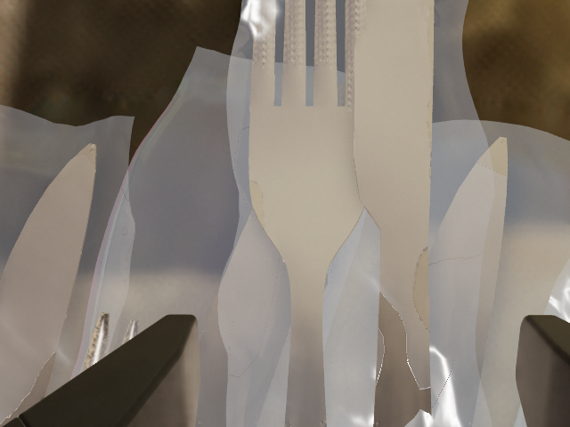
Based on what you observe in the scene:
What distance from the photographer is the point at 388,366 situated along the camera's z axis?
0.442ft

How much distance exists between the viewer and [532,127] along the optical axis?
153mm

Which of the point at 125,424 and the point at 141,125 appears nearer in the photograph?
the point at 125,424

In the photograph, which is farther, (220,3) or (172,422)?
(220,3)

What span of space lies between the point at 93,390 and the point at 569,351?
2.08 inches

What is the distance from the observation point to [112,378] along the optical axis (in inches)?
3.36

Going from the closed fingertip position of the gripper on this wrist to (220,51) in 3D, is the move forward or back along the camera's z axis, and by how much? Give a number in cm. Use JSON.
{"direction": "forward", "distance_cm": 4.6}

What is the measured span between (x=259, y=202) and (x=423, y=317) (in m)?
0.034

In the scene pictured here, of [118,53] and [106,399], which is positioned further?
[118,53]

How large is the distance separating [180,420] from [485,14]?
0.334 ft

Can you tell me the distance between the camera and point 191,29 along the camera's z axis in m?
0.158

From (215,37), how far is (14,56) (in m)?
0.039

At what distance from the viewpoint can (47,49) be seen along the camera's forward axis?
0.157 m

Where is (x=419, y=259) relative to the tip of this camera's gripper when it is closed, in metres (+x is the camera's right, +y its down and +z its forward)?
(0.013, -0.011, 0.027)

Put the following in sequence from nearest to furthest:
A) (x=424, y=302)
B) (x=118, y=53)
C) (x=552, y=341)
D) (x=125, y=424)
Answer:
(x=125, y=424), (x=552, y=341), (x=424, y=302), (x=118, y=53)

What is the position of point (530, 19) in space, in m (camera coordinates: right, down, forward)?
(0.047, -0.037, 0.157)

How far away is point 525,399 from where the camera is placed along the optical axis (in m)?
0.106

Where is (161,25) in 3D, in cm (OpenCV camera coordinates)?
(-2.4, -3.6, 15.8)

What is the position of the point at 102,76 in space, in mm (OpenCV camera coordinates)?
(-35, -26, 156)

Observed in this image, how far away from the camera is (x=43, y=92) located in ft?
0.512

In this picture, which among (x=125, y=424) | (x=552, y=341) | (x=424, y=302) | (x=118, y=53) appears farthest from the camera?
(x=118, y=53)

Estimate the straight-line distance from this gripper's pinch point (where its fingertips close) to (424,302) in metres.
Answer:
0.029

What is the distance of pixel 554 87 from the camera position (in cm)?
15.5

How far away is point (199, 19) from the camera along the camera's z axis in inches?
6.22

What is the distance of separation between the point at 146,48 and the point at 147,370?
86 mm

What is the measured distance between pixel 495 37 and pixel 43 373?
0.104m

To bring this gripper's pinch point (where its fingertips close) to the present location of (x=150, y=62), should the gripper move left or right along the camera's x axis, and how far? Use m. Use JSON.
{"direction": "left", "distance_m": 0.036}
